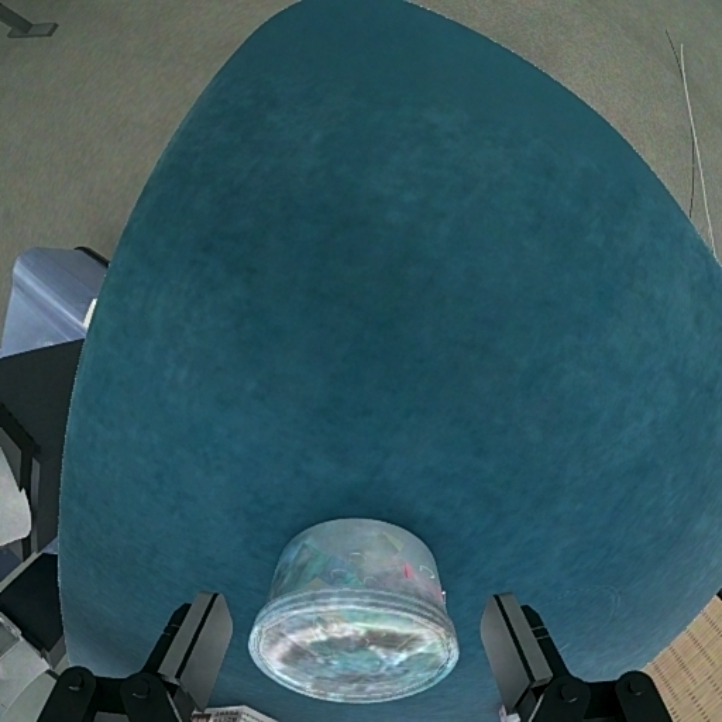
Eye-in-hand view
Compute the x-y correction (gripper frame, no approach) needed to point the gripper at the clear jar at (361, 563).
0.2 cm to the right; 1.7 cm down
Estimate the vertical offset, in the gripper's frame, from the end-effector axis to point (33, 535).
10.3 cm down
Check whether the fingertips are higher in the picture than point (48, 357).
no
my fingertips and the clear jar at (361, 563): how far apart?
4.6 cm
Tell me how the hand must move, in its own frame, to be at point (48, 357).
34.9 cm to the left; 5.5 cm up; 20.1 cm forward
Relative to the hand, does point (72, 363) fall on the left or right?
left
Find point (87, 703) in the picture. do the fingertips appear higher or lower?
higher
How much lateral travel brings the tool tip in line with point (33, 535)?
31.6 cm to the left
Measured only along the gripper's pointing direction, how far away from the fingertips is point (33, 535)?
9.3 cm
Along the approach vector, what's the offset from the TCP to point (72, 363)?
22.6 cm
